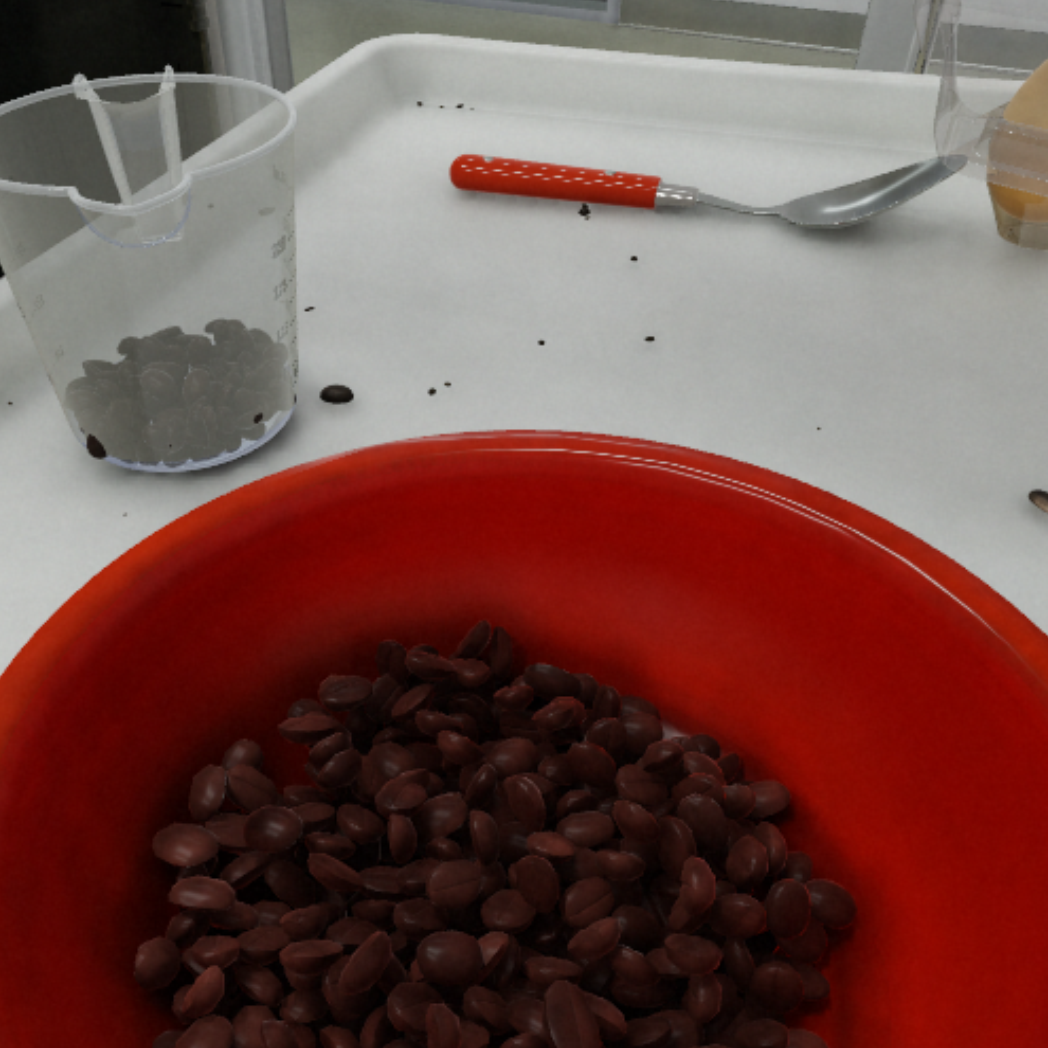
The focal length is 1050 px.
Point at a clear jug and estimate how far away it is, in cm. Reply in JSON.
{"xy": [147, 360], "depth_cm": 26.0}
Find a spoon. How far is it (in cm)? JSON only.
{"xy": [496, 174], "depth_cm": 42.3}
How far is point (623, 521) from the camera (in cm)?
20.0
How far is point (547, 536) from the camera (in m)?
0.205
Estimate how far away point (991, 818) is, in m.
0.156
